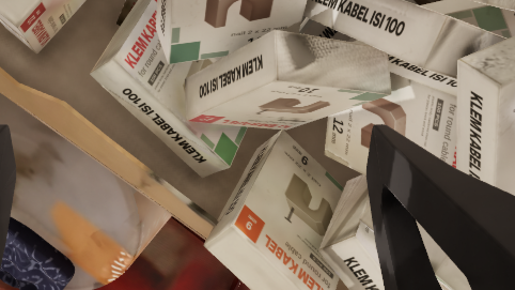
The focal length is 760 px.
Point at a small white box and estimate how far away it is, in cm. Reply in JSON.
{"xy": [253, 96], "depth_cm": 36.0}
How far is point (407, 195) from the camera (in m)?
0.141
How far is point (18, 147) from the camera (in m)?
0.470
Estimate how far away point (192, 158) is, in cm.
42.5
